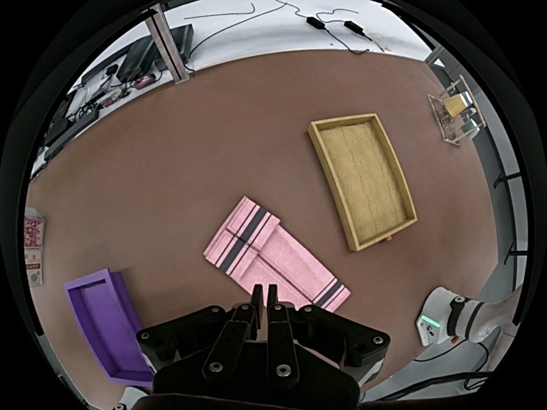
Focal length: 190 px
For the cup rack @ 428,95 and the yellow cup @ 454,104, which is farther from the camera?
The cup rack is further away.
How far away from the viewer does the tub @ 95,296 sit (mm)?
Somewhere near 349 mm.
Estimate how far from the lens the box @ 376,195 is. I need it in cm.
Estimated at 44.3 cm.
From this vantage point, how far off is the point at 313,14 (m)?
Estimated at 0.569 m.
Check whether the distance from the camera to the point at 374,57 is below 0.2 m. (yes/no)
No.
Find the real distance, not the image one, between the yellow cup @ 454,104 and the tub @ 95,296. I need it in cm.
About 137.9 cm.
